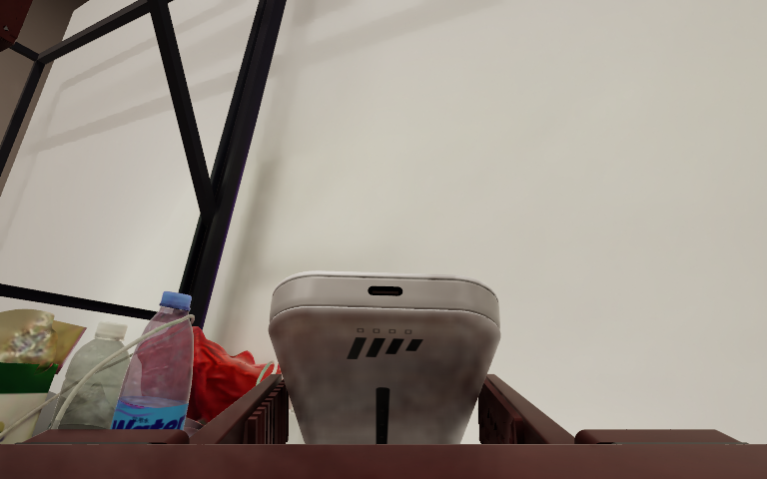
Prompt: How big is the gap between the gripper tips and the white charging cable located at column 68, row 402?
1: 1723 millimeters 2: 162 millimeters 3: 357 millimeters 4: 784 millimeters
Response: 3

